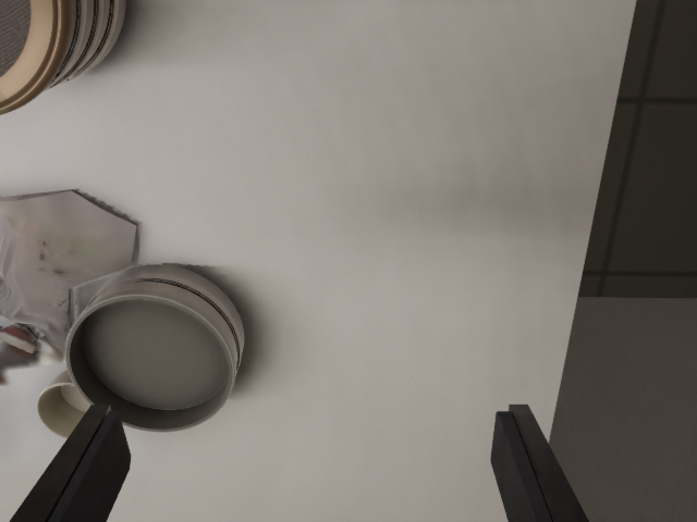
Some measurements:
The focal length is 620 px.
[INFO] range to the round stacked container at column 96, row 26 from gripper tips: 0.144 m.
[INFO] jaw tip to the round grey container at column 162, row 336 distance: 0.141 m.
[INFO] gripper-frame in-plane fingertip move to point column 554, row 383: Right: 0.104 m; down: 0.079 m.
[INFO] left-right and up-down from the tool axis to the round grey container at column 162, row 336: Left: 0.069 m; down: 0.045 m.
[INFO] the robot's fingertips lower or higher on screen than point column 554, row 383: Lower.
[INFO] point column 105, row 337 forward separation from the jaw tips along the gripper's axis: 0.115 m.
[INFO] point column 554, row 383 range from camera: 0.287 m.
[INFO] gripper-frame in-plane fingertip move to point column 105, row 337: Left: 0.094 m; down: 0.046 m.
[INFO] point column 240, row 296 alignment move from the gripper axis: Left: 0.038 m; down: 0.034 m.
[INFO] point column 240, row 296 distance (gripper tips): 0.139 m.
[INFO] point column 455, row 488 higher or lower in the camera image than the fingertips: Lower.
